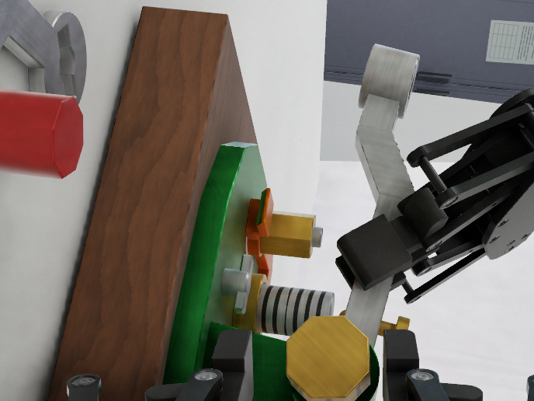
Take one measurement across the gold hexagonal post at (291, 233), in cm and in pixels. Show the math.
Physical size ~ 1.5 cm
Opposite edges: (289, 256), (294, 213)
Size in pixels = sqrt((294 - 289)**2 + (256 - 213)**2) = 43 px
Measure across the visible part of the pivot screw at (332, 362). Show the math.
Physical size ~ 2.0 cm
Opposite edges: (286, 362), (370, 362)
Size in pixels = 370 - 286 = 84 px
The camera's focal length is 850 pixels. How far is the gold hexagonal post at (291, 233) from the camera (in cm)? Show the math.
Distance from the camera = focal length * physical size / size in pixels = 850 * 1.5 / 43 = 29.7 cm
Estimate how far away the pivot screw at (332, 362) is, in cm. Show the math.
Distance from the camera = focal length * physical size / size in pixels = 850 * 2.0 / 84 = 20.2 cm
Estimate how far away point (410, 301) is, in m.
0.334
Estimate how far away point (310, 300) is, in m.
0.274
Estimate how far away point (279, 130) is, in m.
0.598
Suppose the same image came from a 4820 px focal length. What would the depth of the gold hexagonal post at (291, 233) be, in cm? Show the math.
Distance from the camera = focal length * physical size / size in pixels = 4820 * 1.5 / 43 = 168.1 cm
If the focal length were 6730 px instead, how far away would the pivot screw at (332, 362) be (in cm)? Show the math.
Distance from the camera = focal length * physical size / size in pixels = 6730 * 2.0 / 84 = 160.2 cm
